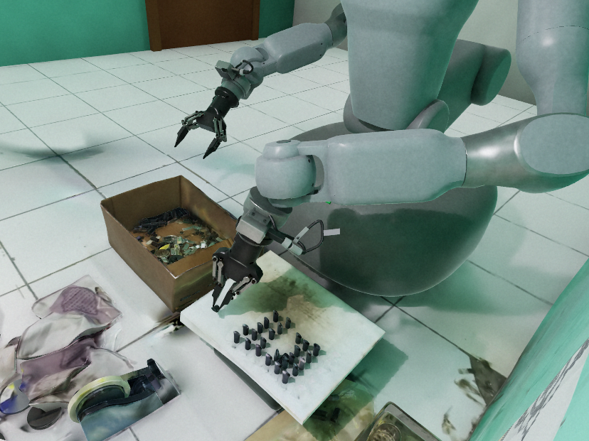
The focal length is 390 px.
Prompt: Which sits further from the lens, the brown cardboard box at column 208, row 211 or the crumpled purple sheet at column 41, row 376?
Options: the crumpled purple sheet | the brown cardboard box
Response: the brown cardboard box

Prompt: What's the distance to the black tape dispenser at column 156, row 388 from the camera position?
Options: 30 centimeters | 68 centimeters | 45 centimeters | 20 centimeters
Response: 68 centimeters

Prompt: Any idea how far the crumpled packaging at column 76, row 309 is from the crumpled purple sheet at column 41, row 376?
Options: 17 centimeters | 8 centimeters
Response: 17 centimeters

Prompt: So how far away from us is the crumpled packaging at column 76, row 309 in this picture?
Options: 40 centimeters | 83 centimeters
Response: 83 centimeters

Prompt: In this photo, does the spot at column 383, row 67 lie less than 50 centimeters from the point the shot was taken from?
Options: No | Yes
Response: No

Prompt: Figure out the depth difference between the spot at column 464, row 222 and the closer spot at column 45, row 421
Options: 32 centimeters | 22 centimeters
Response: 22 centimeters

